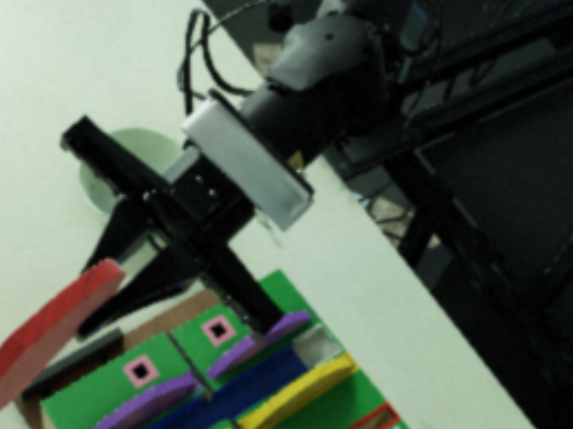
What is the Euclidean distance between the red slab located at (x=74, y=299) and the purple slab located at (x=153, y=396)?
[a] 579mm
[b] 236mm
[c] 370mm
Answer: c
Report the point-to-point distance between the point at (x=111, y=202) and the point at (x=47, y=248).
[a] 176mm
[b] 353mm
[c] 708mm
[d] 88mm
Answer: d
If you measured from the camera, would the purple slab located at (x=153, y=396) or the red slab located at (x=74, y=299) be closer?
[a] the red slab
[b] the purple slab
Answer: a
